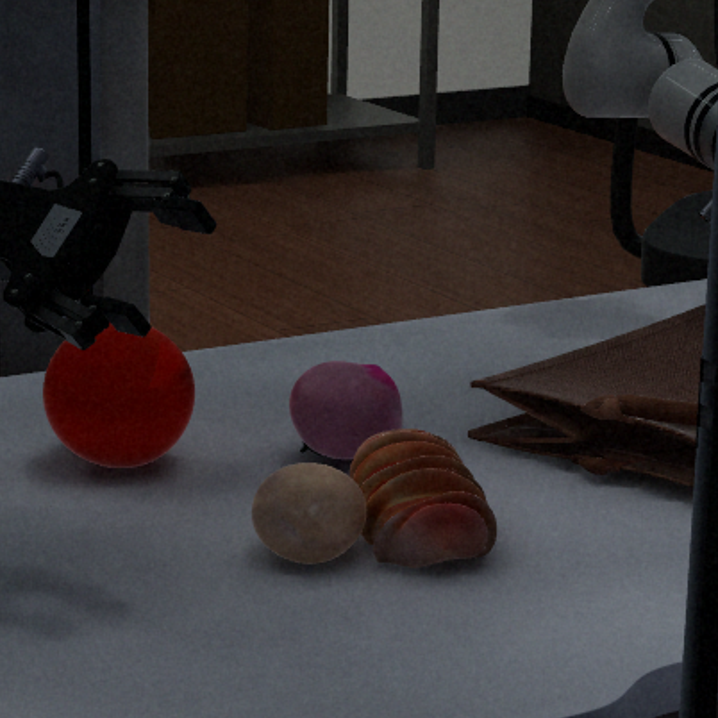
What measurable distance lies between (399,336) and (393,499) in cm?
41.4

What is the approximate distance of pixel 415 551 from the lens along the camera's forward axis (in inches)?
51.14

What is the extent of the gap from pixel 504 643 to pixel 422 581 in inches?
3.50

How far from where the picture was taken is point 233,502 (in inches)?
55.19

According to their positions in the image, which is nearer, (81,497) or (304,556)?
(304,556)

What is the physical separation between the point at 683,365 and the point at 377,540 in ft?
1.106

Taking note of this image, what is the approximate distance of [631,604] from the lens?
126.7cm

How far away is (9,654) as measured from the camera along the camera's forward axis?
1.190 meters

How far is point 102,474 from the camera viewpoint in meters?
1.444

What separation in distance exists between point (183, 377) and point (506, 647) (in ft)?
1.015

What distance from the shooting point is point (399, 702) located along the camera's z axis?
114.6 cm

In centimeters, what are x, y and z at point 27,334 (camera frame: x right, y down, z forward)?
(-24.1, -1.8, 187.3)

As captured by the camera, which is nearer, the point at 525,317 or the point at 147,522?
the point at 147,522

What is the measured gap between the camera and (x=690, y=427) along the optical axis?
4.796ft

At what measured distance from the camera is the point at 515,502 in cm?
141.1

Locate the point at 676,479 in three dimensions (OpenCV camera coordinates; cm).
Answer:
(17.5, 6.7, 141.7)

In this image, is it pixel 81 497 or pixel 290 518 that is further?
pixel 81 497

